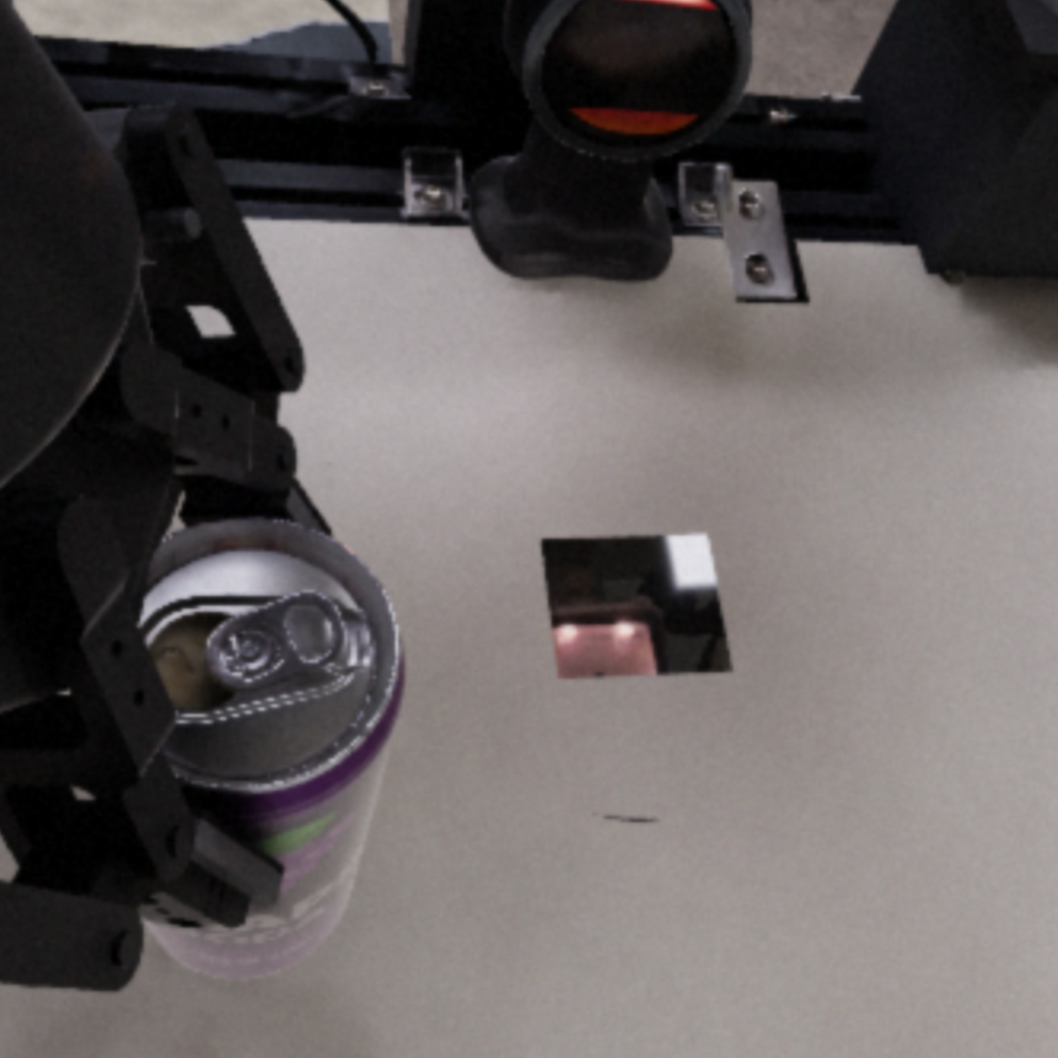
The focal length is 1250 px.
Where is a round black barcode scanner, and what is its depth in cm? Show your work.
Location: (584, 11)
Opposite edges: (513, 71), (729, 114)
Span in pixels = sqrt((729 - 513)^2 + (114 - 71)^2) = 220 px
Physical span: about 8.9 cm
Depth = focal length * physical span / span in pixels = 1250 * 8.9 / 220 = 50.6 cm
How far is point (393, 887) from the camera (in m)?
0.423
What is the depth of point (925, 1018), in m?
0.447
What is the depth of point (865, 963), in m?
0.451
